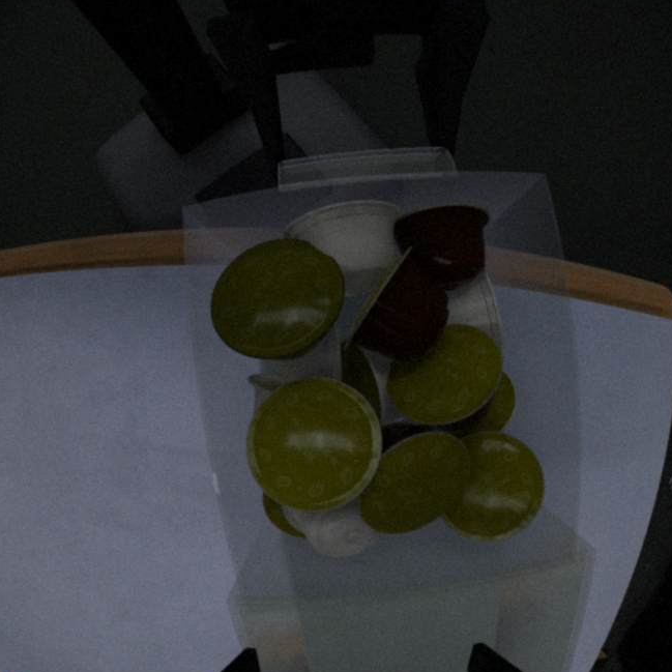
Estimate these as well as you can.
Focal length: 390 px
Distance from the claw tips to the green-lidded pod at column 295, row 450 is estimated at 84 mm.
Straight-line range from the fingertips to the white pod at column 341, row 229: 160 mm.
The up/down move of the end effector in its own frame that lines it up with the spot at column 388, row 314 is 107 mm up.
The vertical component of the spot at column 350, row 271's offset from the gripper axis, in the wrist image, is 124 mm up.
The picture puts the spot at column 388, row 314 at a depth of 156 mm.
